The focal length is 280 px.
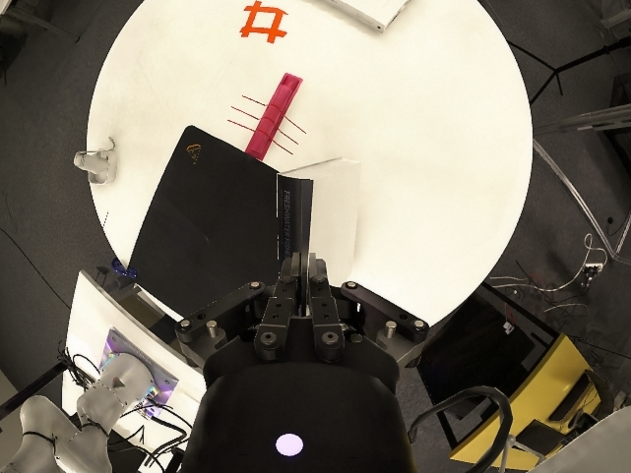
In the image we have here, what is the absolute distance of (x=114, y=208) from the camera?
604mm

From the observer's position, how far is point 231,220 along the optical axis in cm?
59.7

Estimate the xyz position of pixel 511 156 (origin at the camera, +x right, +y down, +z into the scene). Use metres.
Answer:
(0.474, -0.186, 0.548)

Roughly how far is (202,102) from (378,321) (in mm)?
610

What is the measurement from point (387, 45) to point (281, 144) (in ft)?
1.092

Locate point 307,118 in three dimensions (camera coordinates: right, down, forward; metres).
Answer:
(-0.016, -0.246, 0.554)

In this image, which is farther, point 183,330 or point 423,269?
point 423,269

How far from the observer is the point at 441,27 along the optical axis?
0.497m

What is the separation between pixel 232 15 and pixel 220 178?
41.0 cm

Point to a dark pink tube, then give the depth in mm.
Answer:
[270,123], 533 mm

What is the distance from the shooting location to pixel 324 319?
0.125 m

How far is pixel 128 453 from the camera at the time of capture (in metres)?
0.694

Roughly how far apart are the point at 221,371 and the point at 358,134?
54.4 centimetres

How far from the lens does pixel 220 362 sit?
0.105 m

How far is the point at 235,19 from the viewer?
0.511m

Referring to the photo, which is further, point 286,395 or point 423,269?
point 423,269

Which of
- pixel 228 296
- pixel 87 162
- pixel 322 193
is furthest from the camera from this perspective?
pixel 87 162

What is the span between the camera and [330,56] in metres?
0.526
